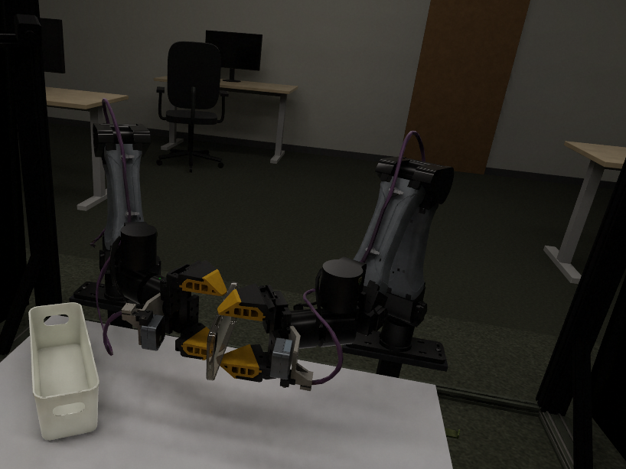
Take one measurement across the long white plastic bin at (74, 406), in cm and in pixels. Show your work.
Physical span ≈ 9.5 cm
Edges: (32, 375), (95, 363)
Span in pixels = √((95 - 32)² + (375 - 363)²) = 64 px
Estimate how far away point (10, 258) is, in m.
2.166
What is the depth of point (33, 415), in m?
0.853
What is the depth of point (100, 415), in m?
0.864
